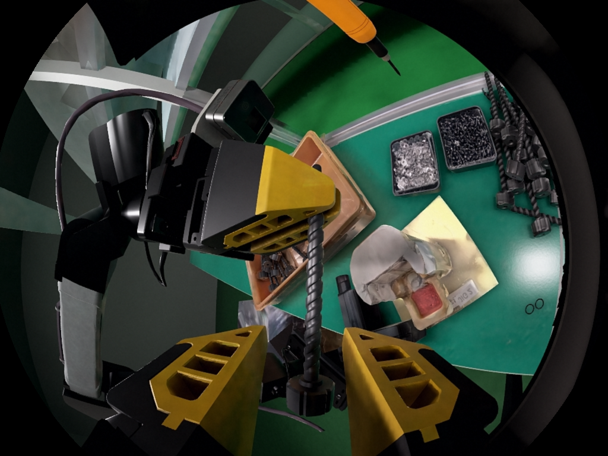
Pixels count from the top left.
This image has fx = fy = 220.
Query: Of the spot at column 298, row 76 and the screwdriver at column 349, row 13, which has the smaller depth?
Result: The screwdriver at column 349, row 13.
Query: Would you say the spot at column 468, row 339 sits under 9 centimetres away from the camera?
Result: Nope.
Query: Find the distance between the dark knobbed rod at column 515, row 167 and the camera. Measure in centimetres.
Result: Approx. 14.8 centimetres.
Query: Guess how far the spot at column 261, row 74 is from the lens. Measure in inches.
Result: Approx. 43.3 inches.
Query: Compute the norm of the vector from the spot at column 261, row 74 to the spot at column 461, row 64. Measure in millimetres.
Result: Approx. 1226 millimetres.
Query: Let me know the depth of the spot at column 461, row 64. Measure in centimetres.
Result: Approx. 23.2 centimetres.
